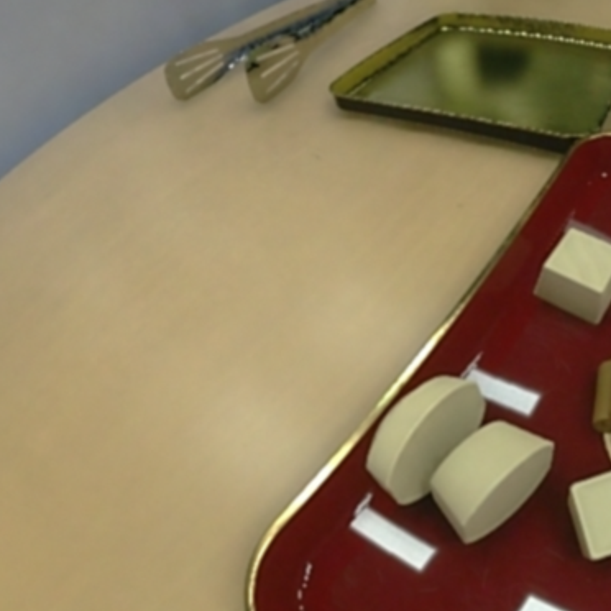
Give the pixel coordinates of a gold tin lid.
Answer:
(554, 63)

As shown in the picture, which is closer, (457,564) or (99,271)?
(457,564)

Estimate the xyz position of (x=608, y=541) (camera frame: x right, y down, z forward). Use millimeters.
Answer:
(69, 60, 84)

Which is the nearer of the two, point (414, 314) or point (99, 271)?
point (414, 314)

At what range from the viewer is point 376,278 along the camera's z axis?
0.597 feet

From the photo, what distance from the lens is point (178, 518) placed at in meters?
0.142

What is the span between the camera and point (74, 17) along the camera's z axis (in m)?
0.431

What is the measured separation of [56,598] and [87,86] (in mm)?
548

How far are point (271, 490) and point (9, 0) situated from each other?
56.1 cm

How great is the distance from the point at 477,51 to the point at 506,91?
0.244 feet

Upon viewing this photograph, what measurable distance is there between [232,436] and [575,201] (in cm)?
16.7

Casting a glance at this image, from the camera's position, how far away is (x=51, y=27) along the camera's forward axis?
41.9 centimetres

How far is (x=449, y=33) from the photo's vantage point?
32.8 cm

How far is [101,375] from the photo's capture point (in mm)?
194

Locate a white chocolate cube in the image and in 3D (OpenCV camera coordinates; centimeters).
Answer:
[593,273], at (9.3, -0.8, 12.8)

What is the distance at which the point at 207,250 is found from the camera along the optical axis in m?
0.226

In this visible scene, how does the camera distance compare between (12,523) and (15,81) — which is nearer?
(12,523)

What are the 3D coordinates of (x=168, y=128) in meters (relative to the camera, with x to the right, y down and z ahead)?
(-0.116, -0.139, 0.345)

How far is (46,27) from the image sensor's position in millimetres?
415
